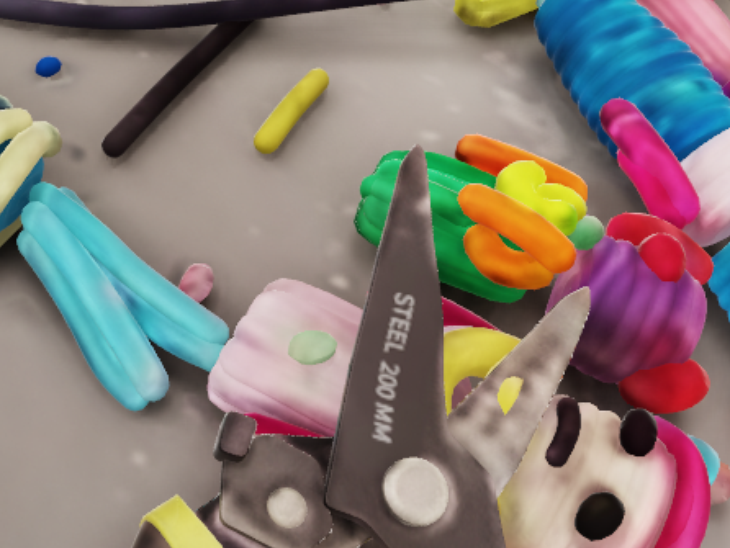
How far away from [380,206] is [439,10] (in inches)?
3.66

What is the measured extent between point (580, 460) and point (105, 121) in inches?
5.06

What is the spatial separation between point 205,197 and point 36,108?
42 millimetres

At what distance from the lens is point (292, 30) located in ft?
1.074

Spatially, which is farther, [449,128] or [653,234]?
[449,128]

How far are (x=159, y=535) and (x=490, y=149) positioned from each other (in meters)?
0.129

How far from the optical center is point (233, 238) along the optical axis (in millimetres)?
282

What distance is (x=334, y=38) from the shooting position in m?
0.331

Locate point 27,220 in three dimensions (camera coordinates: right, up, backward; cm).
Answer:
(-6.6, 1.0, -25.4)

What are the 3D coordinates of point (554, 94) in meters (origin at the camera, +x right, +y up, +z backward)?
(0.049, 0.047, -0.345)

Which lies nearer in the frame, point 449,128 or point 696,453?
point 696,453

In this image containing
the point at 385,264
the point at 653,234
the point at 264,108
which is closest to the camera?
the point at 385,264

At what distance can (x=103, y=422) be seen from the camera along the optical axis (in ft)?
0.807

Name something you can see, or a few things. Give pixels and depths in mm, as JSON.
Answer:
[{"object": "blue doll", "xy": [707, 146], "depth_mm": 308}]

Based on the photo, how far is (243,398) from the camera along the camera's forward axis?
0.801 ft

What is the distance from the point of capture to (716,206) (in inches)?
12.04

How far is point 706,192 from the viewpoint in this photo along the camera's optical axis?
307 millimetres

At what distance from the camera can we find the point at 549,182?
0.966 feet
